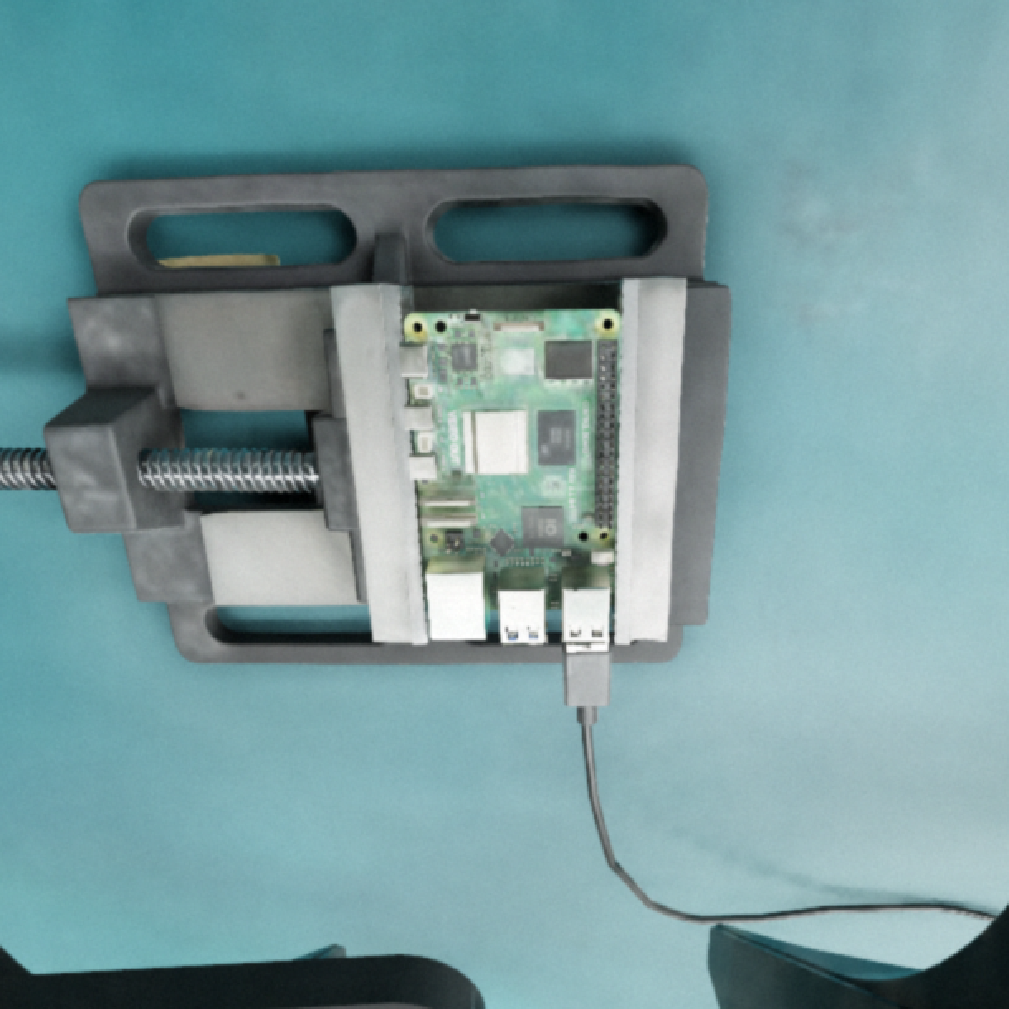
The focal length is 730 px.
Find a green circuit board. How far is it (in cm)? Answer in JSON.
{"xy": [554, 449], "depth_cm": 20.0}
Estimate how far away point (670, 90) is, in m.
0.22
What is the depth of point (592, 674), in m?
0.21
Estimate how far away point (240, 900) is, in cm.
33.5
